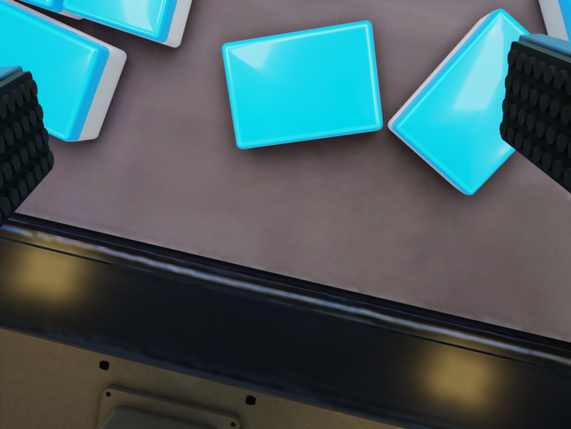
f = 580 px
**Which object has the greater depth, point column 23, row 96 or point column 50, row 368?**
point column 50, row 368

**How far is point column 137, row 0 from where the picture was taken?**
around 0.193 m

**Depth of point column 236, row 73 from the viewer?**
around 0.194 m

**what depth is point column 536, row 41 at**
around 0.108 m

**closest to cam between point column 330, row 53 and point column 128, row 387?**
point column 330, row 53

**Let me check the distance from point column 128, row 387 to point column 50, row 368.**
around 0.102 m

